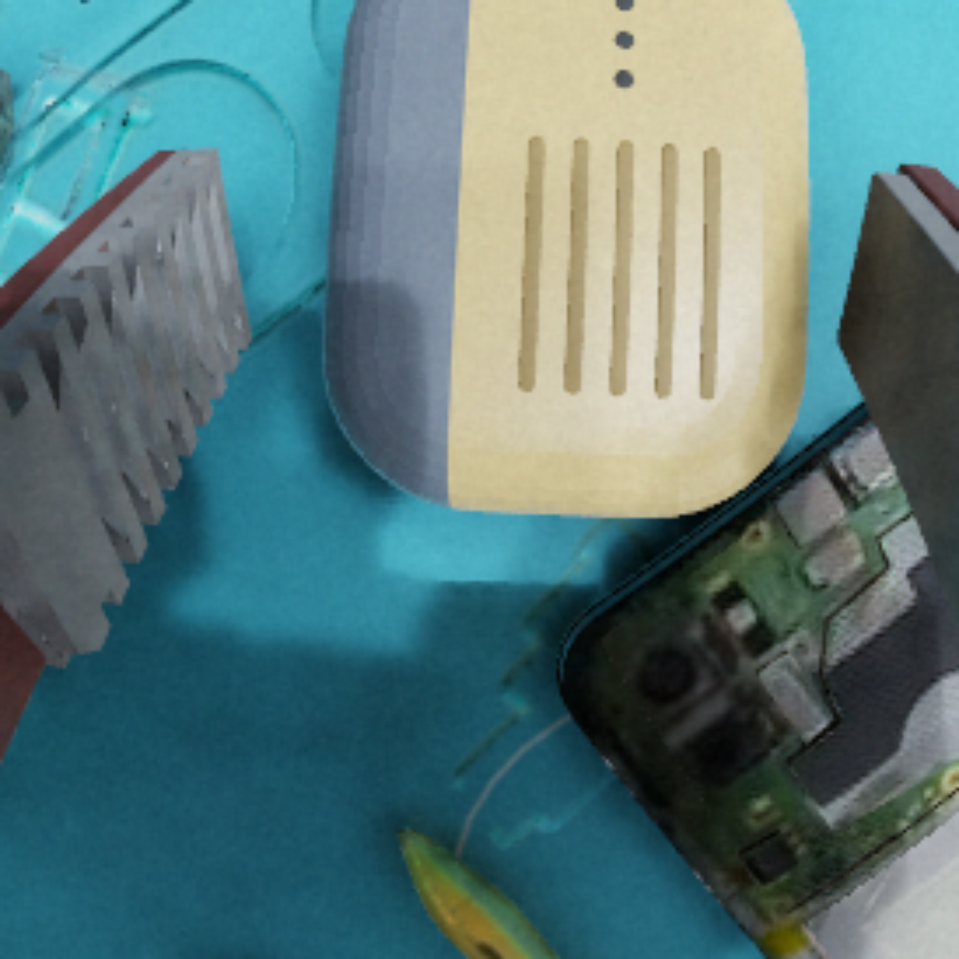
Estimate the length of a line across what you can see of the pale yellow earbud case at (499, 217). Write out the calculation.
Actual size ≈ 4.4 cm
Endpoints: (329, 217), (807, 217)
Size in pixels = 807 - 329 = 478 px
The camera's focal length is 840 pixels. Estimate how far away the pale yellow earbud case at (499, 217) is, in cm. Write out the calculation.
Depth = focal length × actual size / size in pixels = 840 × 4.4 / 478 = 7.7 cm
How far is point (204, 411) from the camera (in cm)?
6.9
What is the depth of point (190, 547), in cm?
9.8
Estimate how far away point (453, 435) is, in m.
0.07
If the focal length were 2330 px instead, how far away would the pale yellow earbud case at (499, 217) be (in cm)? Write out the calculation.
Depth = focal length × actual size / size in pixels = 2330 × 4.4 / 478 = 21.4 cm
